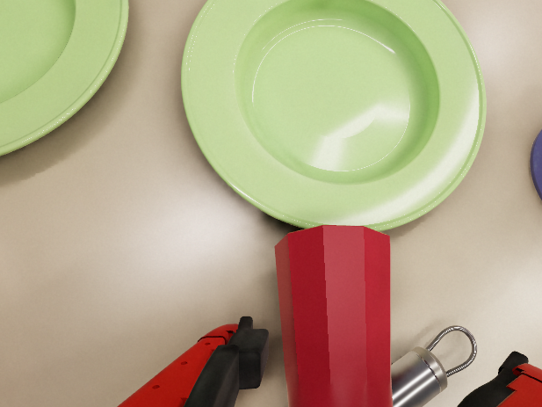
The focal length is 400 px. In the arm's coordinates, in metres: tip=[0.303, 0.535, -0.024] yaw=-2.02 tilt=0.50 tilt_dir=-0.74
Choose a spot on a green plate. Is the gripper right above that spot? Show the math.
Green plate: pixel (364, 49)
Where the gripper would land: (310, 326)
Error right in the image ≈ 0.025 m
Error up in the image ≈ 0.121 m
Image right, in the arm's axes = (cos(yaw), sin(yaw)) = (cos(-2.02), sin(-2.02)) = (-0.434, -0.901)
Image up, in the arm's axes = (-sin(yaw), cos(yaw)) = (0.901, -0.434)
Move = error right × image right + error up × image up = 0.025 × (-0.434, -0.901) + 0.121 × (0.901, -0.434) = (0.098, -0.075) m
New position = tip + move = (0.303, 0.535) + (0.098, -0.075) = (0.401, 0.460) m
Length of the move = √(0.098² + (-0.075)²) = 0.123 m
Lined up (within 0.02 m)? 0.123 ≥ 0.02, so no
